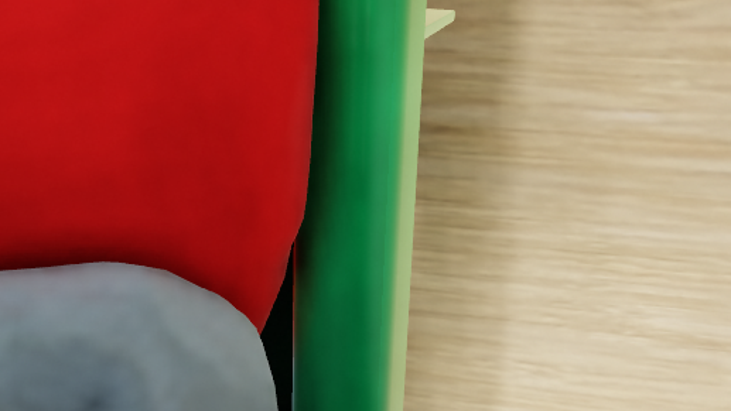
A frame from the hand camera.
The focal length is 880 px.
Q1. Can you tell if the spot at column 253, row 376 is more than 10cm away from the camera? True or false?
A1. false

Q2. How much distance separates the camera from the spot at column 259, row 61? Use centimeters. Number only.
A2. 8.0

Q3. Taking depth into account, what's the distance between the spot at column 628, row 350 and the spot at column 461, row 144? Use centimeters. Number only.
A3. 6.0

